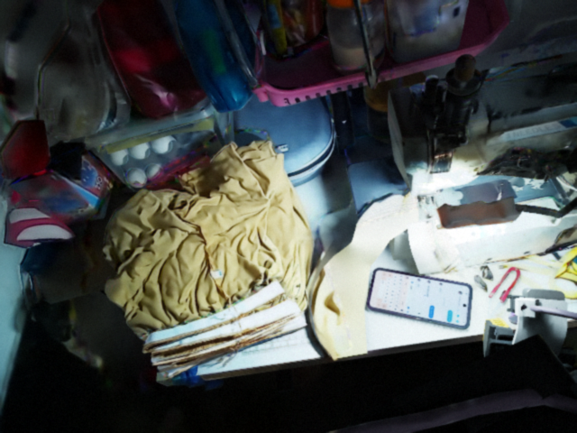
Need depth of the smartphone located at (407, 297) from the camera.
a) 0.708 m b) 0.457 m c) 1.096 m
a
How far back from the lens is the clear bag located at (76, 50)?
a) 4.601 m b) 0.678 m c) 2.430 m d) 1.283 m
b
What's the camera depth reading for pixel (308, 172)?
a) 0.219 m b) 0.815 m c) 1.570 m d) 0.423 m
b
